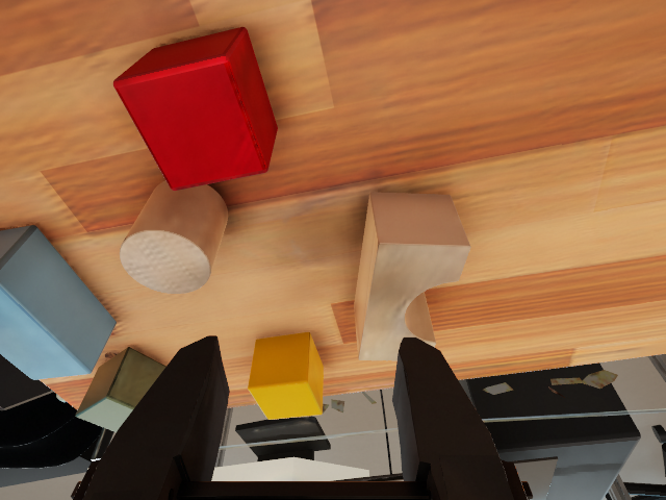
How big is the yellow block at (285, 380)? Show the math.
Actual span ~ 4.0 cm
Edges: (281, 335), (289, 417)
Span in the image = sqrt((289 - 281)**2 + (417 - 335)**2) = 82 px
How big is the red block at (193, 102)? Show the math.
Actual span ~ 3.8 cm
Edges: (175, 42), (219, 182)
Span in the image = sqrt((219 - 175)**2 + (182 - 42)**2) = 147 px
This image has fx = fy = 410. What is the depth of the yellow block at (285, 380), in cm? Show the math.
Distance from the camera = focal length * actual span / span in the image = 410 * 4.0 / 82 = 20.0 cm
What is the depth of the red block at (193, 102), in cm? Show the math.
Distance from the camera = focal length * actual span / span in the image = 410 * 3.8 / 147 = 10.6 cm
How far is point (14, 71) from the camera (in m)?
0.121
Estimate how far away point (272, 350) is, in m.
0.198
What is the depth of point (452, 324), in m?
0.199
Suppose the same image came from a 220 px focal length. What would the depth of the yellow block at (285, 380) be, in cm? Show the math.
Distance from the camera = focal length * actual span / span in the image = 220 * 4.0 / 82 = 10.7 cm
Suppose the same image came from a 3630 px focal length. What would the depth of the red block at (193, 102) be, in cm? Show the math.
Distance from the camera = focal length * actual span / span in the image = 3630 * 3.8 / 147 = 93.8 cm
